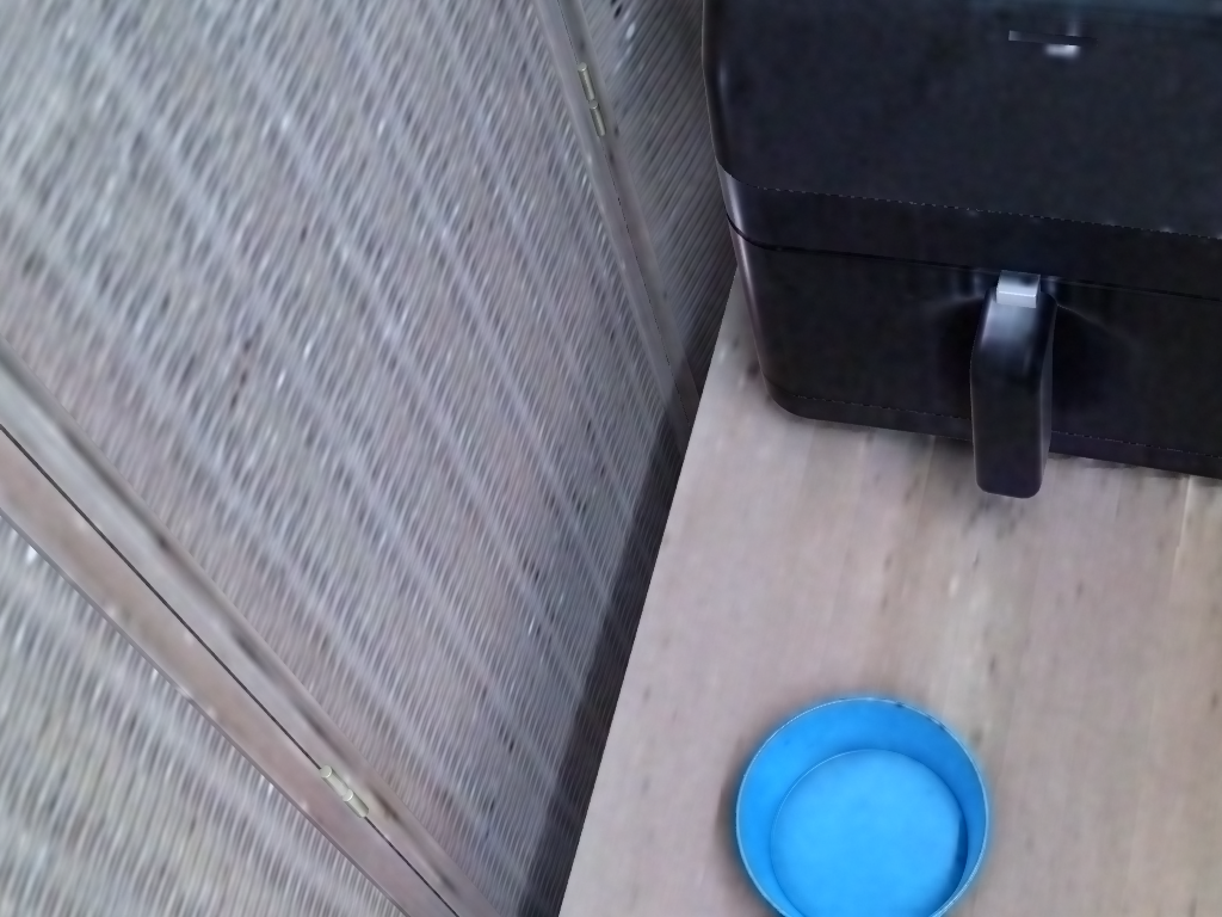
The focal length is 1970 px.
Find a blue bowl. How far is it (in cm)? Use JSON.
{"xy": [838, 789], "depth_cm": 97.2}
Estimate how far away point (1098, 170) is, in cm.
82.9
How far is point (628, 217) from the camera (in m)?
1.107
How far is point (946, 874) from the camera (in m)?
0.941
